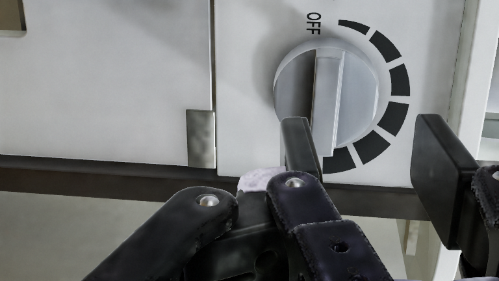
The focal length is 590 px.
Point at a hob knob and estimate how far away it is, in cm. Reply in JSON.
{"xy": [337, 71], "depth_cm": 20.1}
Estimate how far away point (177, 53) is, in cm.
23.0
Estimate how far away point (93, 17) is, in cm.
22.9
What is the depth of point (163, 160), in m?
0.25
